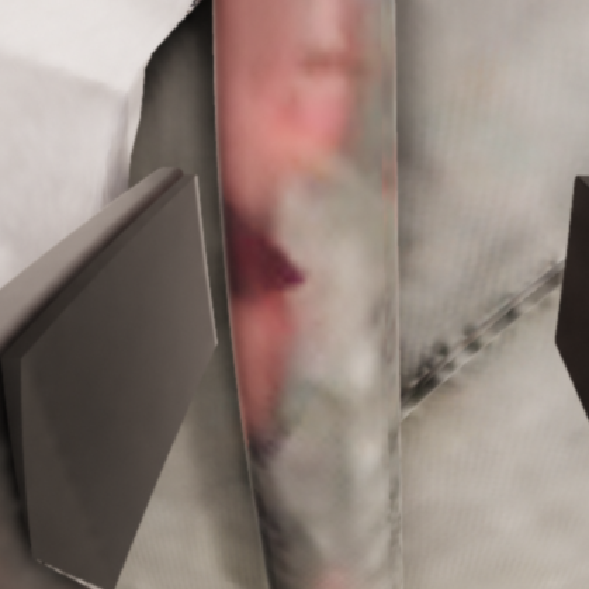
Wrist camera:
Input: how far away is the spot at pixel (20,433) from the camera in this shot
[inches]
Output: It's roughly 1.8 in from the lens.
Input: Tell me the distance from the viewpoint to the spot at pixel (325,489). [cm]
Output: About 12.1 cm from the camera.
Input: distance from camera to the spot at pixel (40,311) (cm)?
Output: Estimated at 5.3 cm.
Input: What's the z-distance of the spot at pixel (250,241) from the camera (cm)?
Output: 10.0 cm from the camera.
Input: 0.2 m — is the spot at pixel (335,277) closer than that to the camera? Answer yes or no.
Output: Yes
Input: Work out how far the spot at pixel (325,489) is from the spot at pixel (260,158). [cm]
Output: Around 6.6 cm, point to point.
